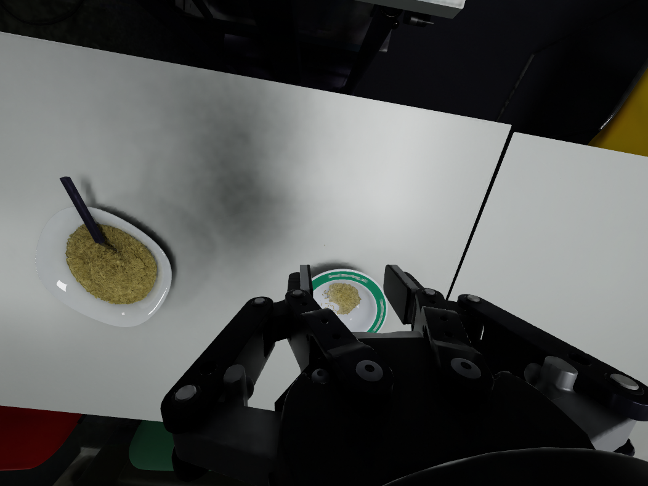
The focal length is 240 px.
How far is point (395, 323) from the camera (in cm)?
49.0
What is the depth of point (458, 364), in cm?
6.4
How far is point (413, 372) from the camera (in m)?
0.07
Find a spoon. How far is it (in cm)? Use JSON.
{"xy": [95, 236], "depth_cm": 38.8}
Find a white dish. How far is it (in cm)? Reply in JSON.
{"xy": [64, 224], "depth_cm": 38.5}
